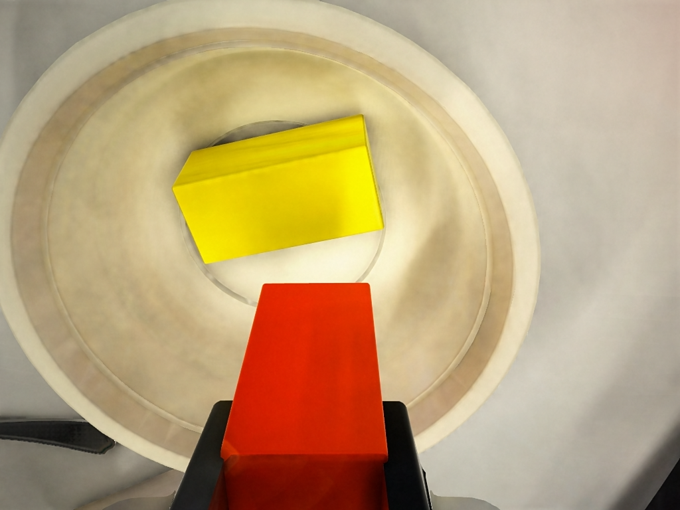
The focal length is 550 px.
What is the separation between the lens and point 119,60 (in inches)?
5.10

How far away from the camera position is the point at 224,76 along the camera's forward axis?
17.4 cm

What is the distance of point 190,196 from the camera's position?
167 millimetres

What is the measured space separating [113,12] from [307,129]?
0.07 metres

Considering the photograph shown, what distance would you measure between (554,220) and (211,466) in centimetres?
16.4

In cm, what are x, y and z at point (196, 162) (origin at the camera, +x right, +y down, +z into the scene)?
(-4.7, -3.0, 17.8)

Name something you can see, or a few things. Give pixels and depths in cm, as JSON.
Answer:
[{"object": "yellow block", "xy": [313, 183], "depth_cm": 16.4}, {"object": "red block", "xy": [317, 410], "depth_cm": 10.2}]

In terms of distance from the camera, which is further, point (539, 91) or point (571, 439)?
point (571, 439)

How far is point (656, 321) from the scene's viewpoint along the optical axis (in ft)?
0.75

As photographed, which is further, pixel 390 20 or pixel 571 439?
pixel 571 439

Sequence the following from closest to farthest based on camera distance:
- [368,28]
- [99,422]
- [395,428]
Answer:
[395,428] < [368,28] < [99,422]

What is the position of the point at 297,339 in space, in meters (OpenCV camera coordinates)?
(-0.009, 0.019, 0.122)

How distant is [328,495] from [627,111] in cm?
16.7

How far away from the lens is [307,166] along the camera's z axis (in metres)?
0.16

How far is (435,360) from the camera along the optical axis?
0.608ft

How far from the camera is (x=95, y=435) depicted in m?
0.26

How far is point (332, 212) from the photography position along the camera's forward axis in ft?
0.56

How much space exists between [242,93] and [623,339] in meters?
0.18
